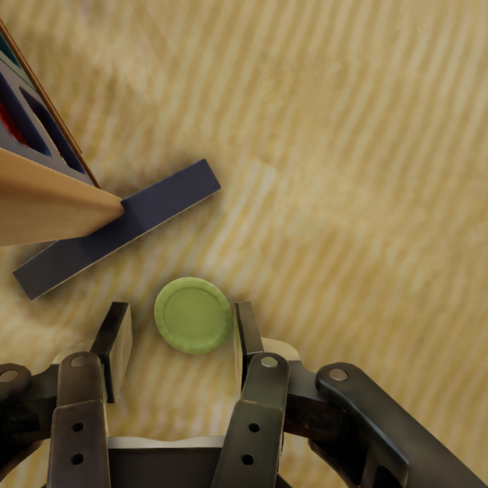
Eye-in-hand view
How far off is the surface at (413, 218) from the fingertips in each gripper direction in millimetres?
96 mm to the right, 39 mm up and 16 mm forward in the gripper frame.
What lateral offset do the fingertips have to make up to be aligned with the surface at (415, 181) in millimetres?
Looks like 96 mm to the right.
what's the forward distance to the surface at (415, 181) from the fingertips along the tool axis
Report lengths in millimetres.
The surface at (415, 181) is 21 mm ahead.
